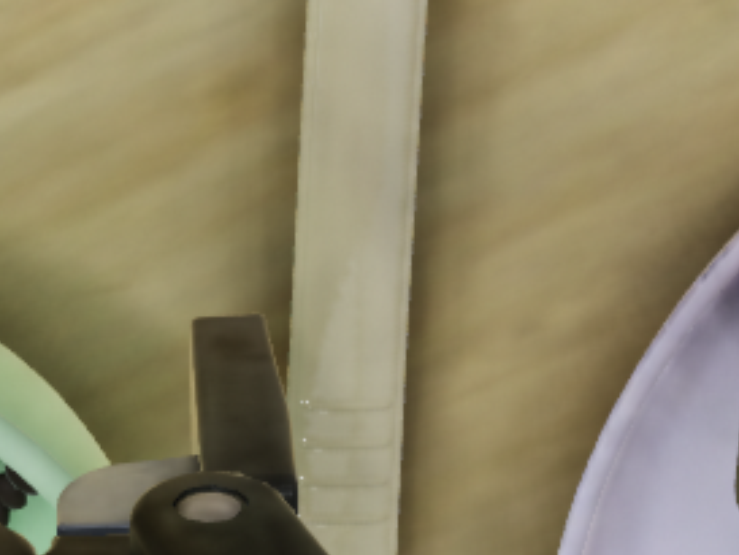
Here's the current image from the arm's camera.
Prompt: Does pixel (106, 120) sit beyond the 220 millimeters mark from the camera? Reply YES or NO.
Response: YES.

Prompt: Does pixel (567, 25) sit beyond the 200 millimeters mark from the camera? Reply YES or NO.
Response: YES.

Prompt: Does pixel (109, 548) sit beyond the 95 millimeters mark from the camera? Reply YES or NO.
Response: YES.

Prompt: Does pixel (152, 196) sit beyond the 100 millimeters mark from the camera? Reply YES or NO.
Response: YES.

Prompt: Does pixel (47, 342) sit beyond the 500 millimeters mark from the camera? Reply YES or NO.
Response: NO.

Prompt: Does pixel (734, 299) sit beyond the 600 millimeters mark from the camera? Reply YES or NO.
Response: NO.

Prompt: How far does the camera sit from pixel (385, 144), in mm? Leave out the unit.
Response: 273

